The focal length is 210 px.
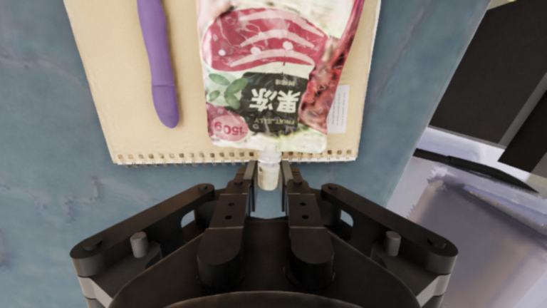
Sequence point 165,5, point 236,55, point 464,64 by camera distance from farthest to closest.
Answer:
point 464,64 → point 165,5 → point 236,55

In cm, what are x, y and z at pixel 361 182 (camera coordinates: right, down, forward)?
(8.6, 2.8, 20.6)

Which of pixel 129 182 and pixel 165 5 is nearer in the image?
pixel 165 5

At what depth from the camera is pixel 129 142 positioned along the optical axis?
174mm

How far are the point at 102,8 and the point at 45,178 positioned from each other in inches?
6.92

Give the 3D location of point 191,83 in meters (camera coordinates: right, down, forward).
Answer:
(-0.063, -0.054, 0.160)

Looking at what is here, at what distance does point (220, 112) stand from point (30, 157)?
208mm

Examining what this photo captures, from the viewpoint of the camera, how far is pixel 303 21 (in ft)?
0.371

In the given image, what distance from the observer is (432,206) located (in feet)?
1.169

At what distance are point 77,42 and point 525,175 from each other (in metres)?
0.964

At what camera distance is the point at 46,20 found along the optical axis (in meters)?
0.163

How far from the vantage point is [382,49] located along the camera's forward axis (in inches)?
6.63

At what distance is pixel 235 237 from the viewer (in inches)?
2.52

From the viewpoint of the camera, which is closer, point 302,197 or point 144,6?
point 302,197

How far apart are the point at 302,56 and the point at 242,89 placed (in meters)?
0.040

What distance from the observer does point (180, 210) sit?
9.3cm

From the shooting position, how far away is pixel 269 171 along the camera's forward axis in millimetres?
146
